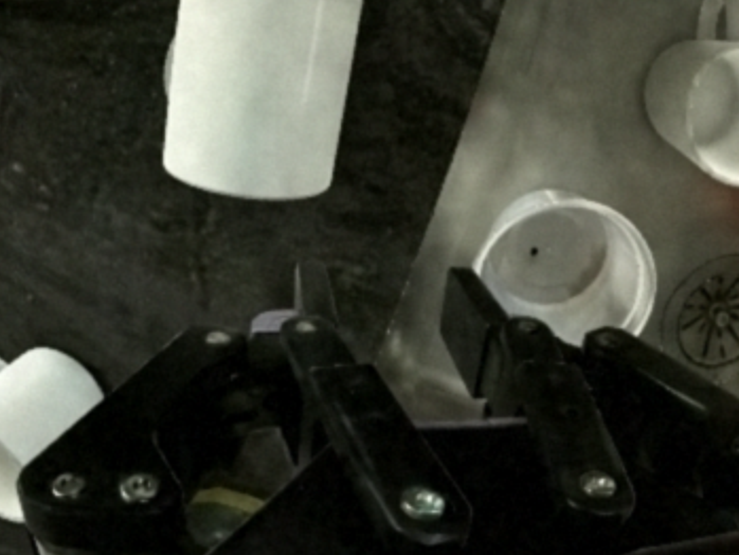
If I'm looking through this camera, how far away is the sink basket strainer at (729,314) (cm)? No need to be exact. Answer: 44 centimetres
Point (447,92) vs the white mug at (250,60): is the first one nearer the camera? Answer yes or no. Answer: no
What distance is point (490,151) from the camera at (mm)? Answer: 392 millimetres
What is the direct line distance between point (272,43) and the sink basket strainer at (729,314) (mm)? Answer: 431 millimetres
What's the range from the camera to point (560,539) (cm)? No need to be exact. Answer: 7 centimetres
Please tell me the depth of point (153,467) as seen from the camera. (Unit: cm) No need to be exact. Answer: 8 centimetres
